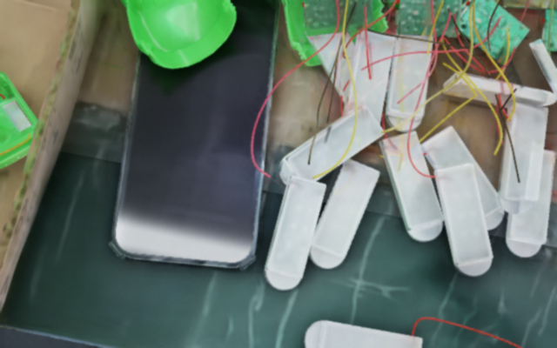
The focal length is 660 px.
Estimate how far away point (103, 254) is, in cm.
34.6
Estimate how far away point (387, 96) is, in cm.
35.9
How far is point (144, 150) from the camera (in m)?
0.35
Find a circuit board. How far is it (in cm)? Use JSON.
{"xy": [353, 18], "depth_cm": 35.0}
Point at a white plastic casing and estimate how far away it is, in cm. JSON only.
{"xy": [349, 208], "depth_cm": 35.0}
